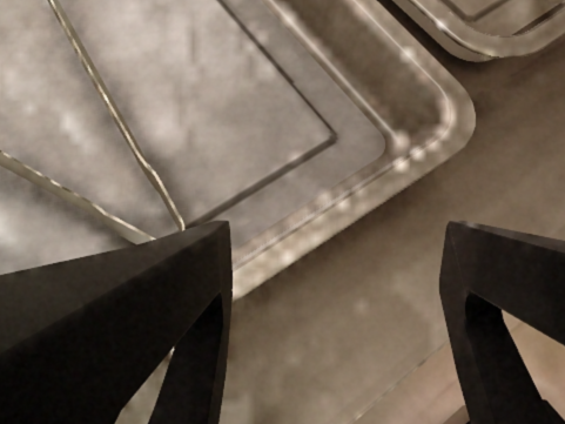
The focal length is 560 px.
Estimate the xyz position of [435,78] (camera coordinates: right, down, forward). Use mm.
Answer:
(77, -68, 281)

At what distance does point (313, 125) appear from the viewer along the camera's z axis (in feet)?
1.01

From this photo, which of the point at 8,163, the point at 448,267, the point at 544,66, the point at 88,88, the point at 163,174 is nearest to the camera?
the point at 448,267

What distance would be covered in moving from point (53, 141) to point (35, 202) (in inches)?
1.41

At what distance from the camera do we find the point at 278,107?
1.023 feet

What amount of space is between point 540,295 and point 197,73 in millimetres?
282

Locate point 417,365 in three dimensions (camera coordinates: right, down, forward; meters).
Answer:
(0.063, 0.071, 0.258)

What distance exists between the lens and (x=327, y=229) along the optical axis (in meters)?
0.24

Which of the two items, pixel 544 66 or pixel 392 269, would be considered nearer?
pixel 392 269

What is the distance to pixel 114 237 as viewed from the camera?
0.902 ft

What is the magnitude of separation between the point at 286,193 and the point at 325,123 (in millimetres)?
48

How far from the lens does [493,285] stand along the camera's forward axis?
7.5cm

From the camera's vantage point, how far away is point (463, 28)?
0.954ft

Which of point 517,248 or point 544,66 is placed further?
point 544,66

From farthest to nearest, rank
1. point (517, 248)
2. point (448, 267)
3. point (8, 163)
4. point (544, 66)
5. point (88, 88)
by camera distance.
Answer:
point (544, 66), point (88, 88), point (8, 163), point (448, 267), point (517, 248)

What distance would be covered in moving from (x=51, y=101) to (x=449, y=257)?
0.27 metres

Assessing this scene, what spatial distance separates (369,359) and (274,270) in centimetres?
6.6

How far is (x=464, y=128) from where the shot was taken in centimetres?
26.9

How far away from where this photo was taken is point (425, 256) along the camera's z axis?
11.05 inches

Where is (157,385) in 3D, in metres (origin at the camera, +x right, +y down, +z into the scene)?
(-0.055, 0.077, 0.249)

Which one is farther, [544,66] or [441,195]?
[544,66]

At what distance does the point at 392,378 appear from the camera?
255 millimetres

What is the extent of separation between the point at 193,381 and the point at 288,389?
0.18m
